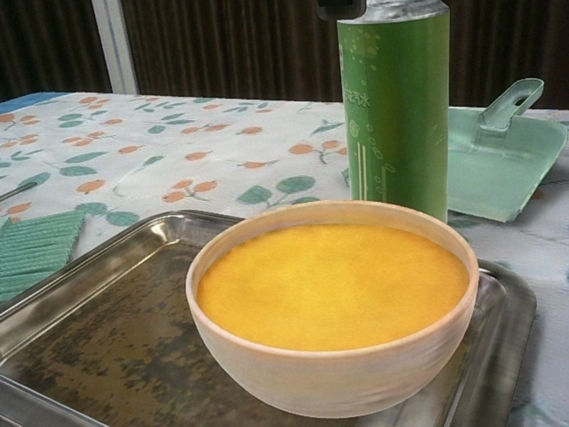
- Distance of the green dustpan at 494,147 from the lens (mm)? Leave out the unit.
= 444
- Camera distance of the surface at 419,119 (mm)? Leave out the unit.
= 280
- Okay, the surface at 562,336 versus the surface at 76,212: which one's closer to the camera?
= surface at 562,336
